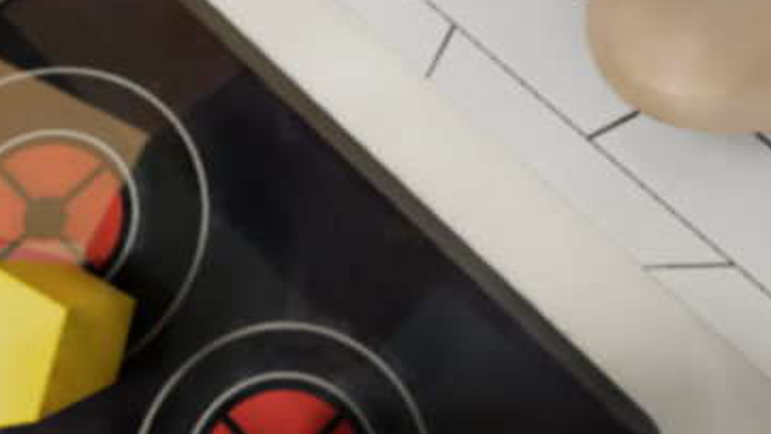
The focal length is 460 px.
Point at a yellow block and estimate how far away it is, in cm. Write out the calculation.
Location: (43, 315)
Edge pixels: (6, 260), (32, 421)
Apparent size = √((32 − 6)² + (421 − 260)²) = 163 px
True size ≈ 3.8 cm
Distance from the camera = focal length × true size / apparent size = 460 × 3.8 / 163 = 10.7 cm
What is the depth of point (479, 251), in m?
0.15
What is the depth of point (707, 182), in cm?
10.6
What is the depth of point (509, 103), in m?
0.14
